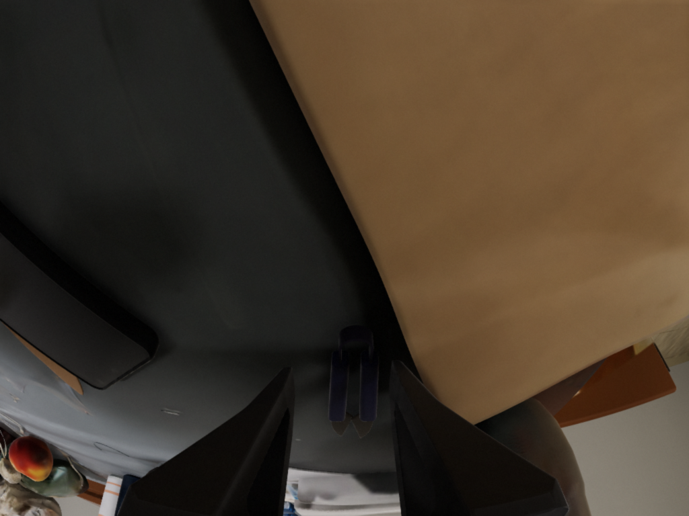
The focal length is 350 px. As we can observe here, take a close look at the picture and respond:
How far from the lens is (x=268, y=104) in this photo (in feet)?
0.244

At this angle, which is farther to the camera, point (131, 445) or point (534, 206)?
point (131, 445)

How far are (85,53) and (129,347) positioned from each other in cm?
10.9

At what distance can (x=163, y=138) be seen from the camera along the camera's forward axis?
3.08 inches

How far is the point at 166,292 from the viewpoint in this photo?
11.4cm

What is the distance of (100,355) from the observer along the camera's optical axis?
0.415 ft

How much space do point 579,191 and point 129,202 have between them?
0.128m

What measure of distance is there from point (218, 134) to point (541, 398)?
213mm

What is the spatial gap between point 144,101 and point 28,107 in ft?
0.146

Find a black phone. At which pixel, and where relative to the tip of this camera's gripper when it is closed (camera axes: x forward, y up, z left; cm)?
(40, 312), offset (-1.1, 1.9, 13.0)

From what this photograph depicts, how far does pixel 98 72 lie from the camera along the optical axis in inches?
2.54

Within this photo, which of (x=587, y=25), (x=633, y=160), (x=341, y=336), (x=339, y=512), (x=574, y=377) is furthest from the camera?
(x=339, y=512)

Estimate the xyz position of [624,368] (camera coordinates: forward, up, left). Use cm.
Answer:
(41.4, -17.7, -44.6)

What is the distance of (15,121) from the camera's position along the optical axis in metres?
0.068

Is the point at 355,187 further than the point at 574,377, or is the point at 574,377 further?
the point at 574,377

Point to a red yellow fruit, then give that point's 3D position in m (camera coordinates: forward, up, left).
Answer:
(29, 461), at (0.278, -0.278, 0.429)

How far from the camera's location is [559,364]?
11.5cm

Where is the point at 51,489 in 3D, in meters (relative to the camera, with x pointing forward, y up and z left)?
(0.318, -0.358, 0.453)

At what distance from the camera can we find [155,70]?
0.067 m
